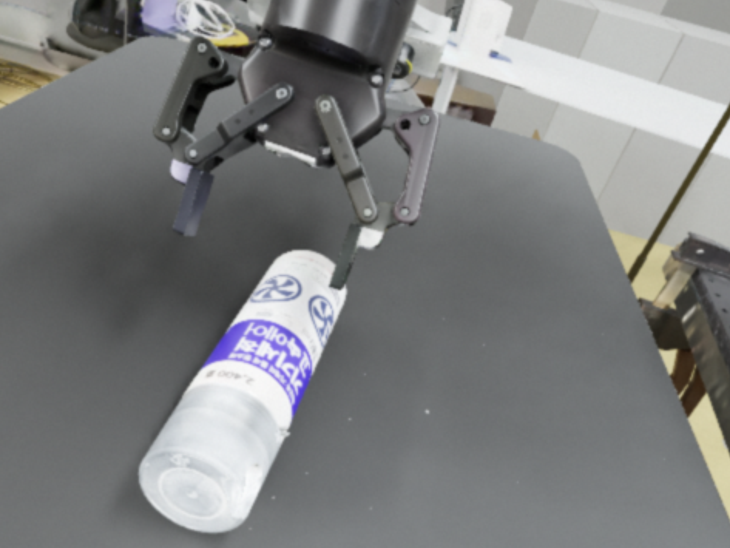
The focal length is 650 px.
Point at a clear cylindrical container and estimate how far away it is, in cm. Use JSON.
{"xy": [223, 422], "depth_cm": 32.0}
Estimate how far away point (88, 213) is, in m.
0.561
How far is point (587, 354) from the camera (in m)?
0.552
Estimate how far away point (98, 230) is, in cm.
54.3
